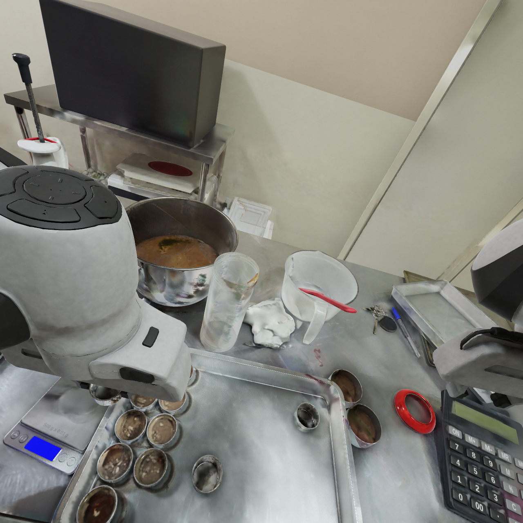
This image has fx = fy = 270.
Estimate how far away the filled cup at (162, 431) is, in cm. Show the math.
Real size: about 4.3 cm
Opposite edges: (148, 424), (174, 437)
Apparent size = sqrt((174 - 148)^2 + (437 - 424)^2) = 29 px
Distance = focal length * real size / apparent size = 270 * 4.3 / 29 = 40.0 cm
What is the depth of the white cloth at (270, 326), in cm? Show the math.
Real size: about 10.6 cm
Opposite edges: (258, 303), (281, 344)
Apparent size = sqrt((281 - 258)^2 + (344 - 303)^2) = 47 px
Distance = focal length * real size / apparent size = 270 * 10.6 / 47 = 60.9 cm
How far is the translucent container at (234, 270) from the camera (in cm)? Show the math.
Real size: about 7.2 cm
Opposite edges: (207, 297), (247, 307)
Apparent size = sqrt((247 - 207)^2 + (307 - 297)^2) = 41 px
Distance = focal length * real size / apparent size = 270 * 7.2 / 41 = 47.4 cm
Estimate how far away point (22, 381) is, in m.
0.427
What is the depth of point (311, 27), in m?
1.395
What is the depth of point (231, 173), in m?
1.932
